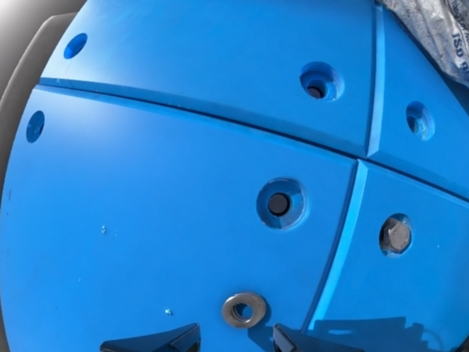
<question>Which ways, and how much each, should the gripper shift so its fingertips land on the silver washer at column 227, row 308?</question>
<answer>left by 0.3 in, then up by 0.3 in, then forward by 1.1 in</answer>
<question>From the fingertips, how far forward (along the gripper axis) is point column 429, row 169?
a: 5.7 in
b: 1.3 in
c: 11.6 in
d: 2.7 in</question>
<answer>b</answer>
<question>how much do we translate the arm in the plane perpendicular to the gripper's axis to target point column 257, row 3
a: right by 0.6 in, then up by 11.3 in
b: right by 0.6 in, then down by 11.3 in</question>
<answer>a</answer>
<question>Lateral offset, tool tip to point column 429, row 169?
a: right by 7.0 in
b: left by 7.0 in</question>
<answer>a</answer>
